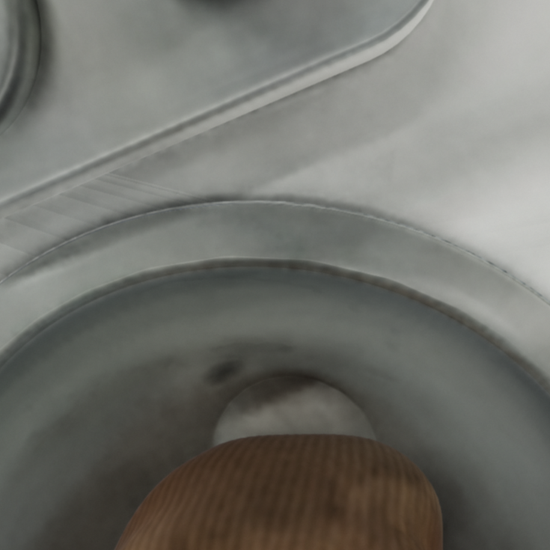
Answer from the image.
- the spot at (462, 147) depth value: 11 cm
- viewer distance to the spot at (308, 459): 13 cm
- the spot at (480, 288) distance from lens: 11 cm
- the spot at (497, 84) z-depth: 10 cm
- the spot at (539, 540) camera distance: 15 cm
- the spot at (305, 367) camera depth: 18 cm
